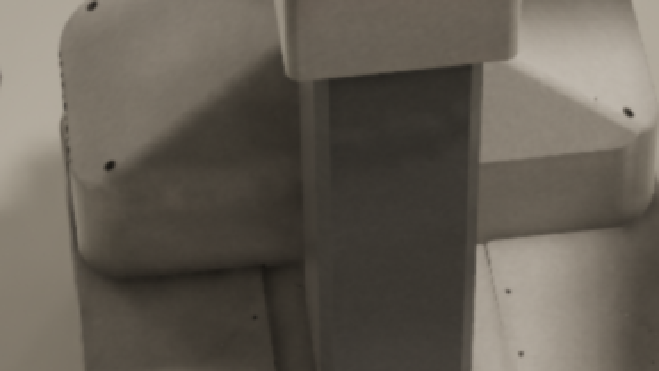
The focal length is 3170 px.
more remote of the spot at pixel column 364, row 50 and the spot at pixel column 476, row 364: the spot at pixel column 476, row 364
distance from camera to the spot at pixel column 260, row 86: 2.52 m
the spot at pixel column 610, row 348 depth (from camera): 2.57 m
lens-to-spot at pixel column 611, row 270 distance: 2.63 m
